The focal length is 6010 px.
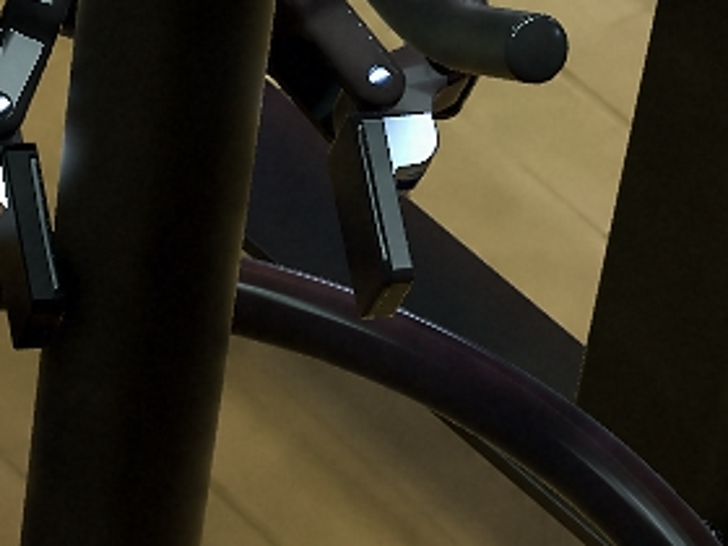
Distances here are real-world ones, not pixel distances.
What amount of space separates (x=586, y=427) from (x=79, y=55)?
26.4 cm

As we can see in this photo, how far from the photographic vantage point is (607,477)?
54.30 inches

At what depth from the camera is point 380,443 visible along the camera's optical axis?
2375 millimetres

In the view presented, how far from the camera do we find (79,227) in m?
1.182

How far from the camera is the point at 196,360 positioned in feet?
3.947

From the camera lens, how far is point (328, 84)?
1250mm

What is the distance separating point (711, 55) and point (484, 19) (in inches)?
41.83

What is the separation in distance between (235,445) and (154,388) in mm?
1161

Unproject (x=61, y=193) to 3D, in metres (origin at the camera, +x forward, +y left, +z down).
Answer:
(1.186, 0.060, -0.016)

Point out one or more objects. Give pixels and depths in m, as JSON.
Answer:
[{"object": "dark coat rack", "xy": [133, 232], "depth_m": 1.174}]

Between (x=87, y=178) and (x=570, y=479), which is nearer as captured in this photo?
(x=87, y=178)

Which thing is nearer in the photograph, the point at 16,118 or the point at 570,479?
the point at 16,118

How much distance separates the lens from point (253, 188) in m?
2.374

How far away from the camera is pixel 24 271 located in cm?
119.5

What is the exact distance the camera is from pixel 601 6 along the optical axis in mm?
2594

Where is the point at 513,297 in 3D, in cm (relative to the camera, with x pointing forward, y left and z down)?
(234.6, -5.8, 1.0)

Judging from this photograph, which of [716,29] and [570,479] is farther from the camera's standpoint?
[716,29]

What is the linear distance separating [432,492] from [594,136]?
0.768ft
